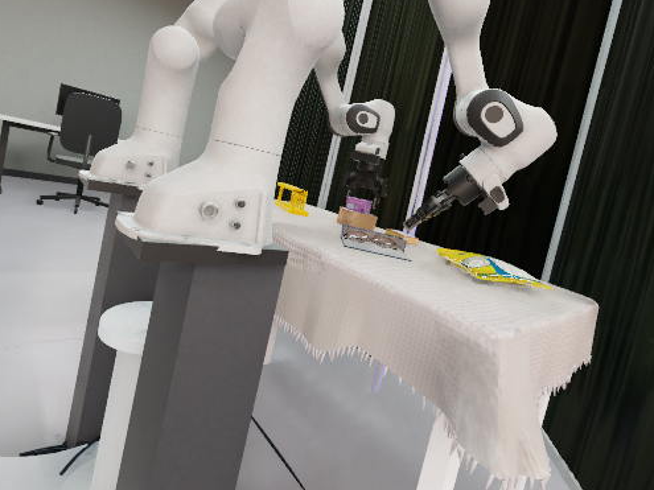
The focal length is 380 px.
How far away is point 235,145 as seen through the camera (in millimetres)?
514

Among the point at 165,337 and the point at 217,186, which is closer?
the point at 217,186

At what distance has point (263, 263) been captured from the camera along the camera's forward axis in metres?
0.546

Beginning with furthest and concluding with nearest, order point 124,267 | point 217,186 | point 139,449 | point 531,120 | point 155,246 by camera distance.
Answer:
point 124,267 > point 531,120 > point 139,449 > point 217,186 > point 155,246

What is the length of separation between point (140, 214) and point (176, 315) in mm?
147

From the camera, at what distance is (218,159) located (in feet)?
1.690

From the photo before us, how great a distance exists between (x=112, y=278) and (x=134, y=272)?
0.151 feet

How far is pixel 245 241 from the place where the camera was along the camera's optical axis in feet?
1.758

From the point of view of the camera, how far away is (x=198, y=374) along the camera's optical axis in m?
0.552

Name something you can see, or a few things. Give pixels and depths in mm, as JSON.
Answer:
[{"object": "open tray", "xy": [369, 233], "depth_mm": 964}, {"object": "yellow food bag", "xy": [482, 264], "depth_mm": 827}]

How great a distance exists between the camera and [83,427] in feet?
3.221

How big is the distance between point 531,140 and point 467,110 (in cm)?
13.3

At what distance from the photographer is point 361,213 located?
1174 mm

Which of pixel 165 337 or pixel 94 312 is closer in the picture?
pixel 165 337

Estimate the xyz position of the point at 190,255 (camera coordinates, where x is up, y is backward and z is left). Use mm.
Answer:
(-11, -477, 170)

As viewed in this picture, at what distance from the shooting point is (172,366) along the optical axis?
531 millimetres

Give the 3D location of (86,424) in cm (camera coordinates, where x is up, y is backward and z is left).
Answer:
(-43.5, -98.4, 59.0)

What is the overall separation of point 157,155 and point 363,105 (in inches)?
23.54
